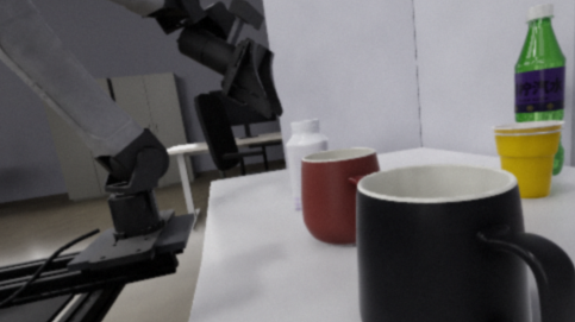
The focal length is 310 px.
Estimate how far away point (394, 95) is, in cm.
87.7
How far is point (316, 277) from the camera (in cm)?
26.0
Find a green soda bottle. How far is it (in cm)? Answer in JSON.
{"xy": [538, 88], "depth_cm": 43.2}
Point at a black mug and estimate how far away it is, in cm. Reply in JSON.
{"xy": [460, 270], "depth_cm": 13.6}
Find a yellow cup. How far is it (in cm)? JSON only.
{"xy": [544, 127], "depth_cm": 35.0}
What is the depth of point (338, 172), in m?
0.29
